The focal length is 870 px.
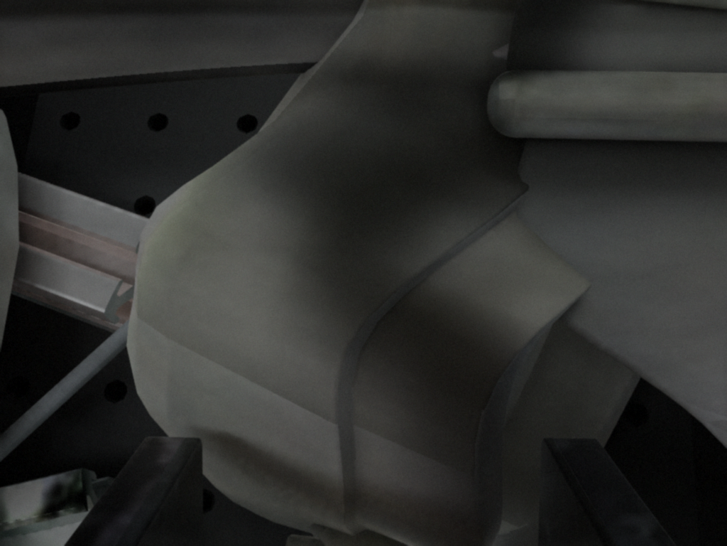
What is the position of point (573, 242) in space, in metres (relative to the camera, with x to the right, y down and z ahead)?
(0.030, -0.004, 0.124)

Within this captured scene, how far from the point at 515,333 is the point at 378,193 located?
2.7 cm

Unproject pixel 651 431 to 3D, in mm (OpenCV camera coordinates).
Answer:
(68, 37, 205)

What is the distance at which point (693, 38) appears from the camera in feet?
0.408

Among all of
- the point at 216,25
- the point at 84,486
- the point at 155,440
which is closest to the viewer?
the point at 155,440

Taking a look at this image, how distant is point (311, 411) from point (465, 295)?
0.085ft

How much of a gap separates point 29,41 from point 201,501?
0.263 ft

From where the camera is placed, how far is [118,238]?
0.204m

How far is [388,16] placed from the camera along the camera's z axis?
13.2 cm

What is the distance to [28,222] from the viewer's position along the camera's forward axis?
0.216m

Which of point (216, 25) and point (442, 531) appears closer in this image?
point (442, 531)

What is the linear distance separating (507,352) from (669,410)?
0.107 meters

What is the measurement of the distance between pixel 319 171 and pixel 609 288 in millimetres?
44

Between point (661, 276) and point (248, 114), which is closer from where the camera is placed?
point (661, 276)

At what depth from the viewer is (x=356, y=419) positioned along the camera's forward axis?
114 mm

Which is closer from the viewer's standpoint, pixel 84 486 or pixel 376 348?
pixel 376 348

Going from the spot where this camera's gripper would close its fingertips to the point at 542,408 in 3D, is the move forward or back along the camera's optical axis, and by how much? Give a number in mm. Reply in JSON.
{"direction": "forward", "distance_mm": 61}

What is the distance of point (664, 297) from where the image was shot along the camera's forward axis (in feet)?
0.402

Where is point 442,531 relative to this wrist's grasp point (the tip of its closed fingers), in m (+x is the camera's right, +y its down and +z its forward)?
(0.010, 0.004, 0.001)

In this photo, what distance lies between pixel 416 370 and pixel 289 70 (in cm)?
5.2

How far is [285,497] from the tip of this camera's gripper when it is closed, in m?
0.016

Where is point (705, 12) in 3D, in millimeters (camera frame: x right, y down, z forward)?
(49, -37, 125)

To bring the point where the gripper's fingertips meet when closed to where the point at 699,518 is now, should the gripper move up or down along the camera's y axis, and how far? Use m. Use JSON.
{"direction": "down", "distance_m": 0.027}

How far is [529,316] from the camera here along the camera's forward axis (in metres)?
0.119

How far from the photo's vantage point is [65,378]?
19.4 cm

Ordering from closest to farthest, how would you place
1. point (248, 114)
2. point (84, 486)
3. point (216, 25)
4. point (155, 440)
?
point (155, 440), point (216, 25), point (84, 486), point (248, 114)

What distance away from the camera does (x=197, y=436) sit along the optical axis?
123 millimetres
